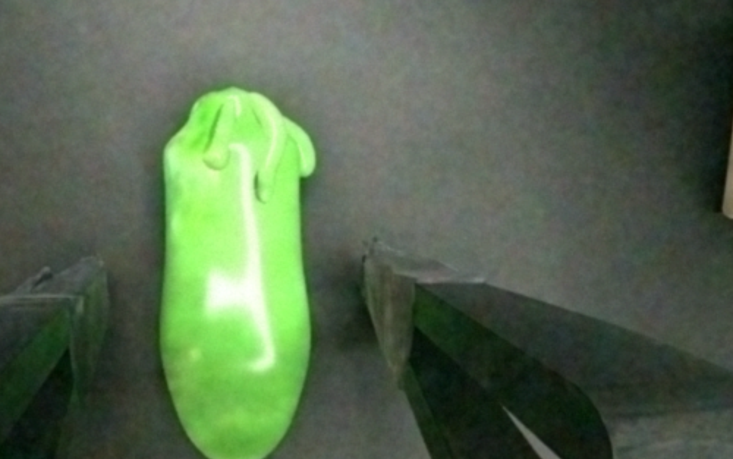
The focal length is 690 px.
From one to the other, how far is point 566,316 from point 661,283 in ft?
0.283

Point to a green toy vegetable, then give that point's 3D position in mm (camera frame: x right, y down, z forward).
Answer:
[229,348], at (-26, 22, 129)

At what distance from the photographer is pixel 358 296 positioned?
16.6 cm

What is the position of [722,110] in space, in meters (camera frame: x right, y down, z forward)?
(0.082, -0.029, 0.184)

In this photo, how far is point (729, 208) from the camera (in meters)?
0.176

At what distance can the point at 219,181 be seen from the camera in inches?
5.07

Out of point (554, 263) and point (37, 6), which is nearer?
point (37, 6)

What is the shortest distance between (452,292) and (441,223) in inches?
2.13

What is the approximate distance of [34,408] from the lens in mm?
110

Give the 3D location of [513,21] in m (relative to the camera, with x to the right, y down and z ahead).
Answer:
(0.033, -0.050, 0.172)

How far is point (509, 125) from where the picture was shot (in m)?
0.173

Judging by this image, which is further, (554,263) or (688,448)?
(554,263)

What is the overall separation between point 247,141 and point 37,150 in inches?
2.20

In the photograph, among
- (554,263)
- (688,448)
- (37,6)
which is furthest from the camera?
(554,263)

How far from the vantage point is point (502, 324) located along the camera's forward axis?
0.333ft

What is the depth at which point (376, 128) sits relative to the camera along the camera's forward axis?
0.542 ft

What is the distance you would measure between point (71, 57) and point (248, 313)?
0.074 m

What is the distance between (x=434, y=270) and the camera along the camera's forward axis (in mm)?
129
